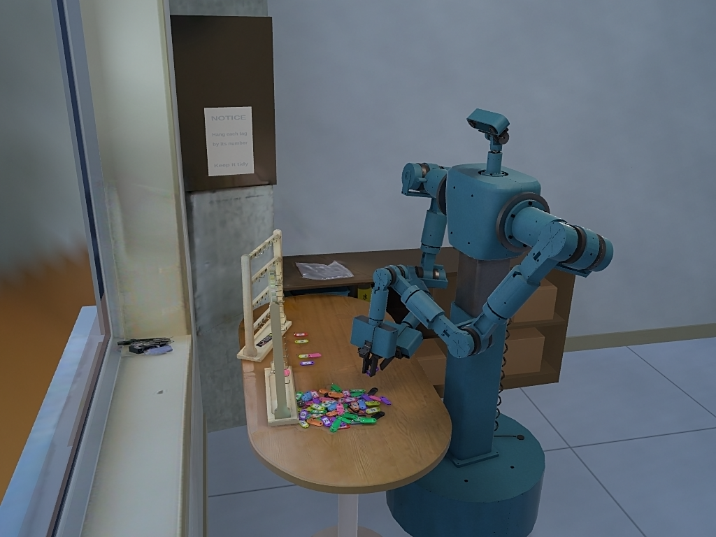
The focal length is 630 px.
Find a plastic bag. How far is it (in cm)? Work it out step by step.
Position in the image: (305, 270)
Opposite edges: (300, 271), (349, 270)
Size in the image = sqrt((349 - 300)^2 + (271 - 270)^2) = 49 px
Physical size: about 21.7 cm
Depth = focal length * physical size / size in the image = 630 * 21.7 / 49 = 279.0 cm
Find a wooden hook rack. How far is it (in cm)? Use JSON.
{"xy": [262, 351], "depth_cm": 221.4}
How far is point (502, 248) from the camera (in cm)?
187.6
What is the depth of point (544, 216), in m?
1.697
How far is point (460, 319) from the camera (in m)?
2.059
